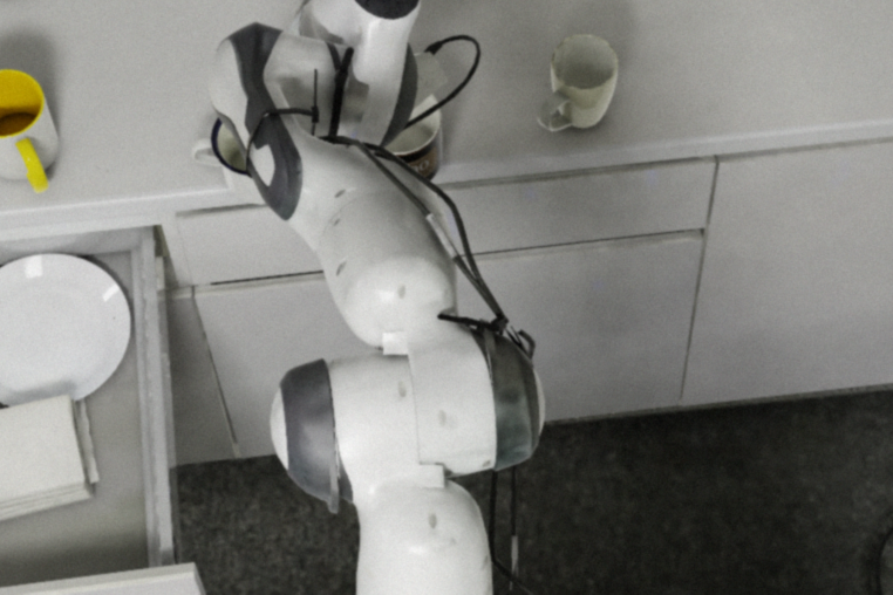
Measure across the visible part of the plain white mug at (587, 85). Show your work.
True span ≈ 6.8 cm
Edges: (551, 77), (612, 92)
Span in pixels = √((612 - 551)² + (92 - 77)²) = 63 px
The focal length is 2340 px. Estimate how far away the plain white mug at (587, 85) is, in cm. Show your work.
Distance = focal length × true span / span in pixels = 2340 × 6.8 / 63 = 252.6 cm
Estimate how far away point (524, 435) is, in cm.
187.6
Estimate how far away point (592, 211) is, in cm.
267.7
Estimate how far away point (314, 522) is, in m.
3.258
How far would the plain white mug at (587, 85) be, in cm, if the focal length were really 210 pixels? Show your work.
Distance = focal length × true span / span in pixels = 210 × 6.8 / 63 = 22.7 cm
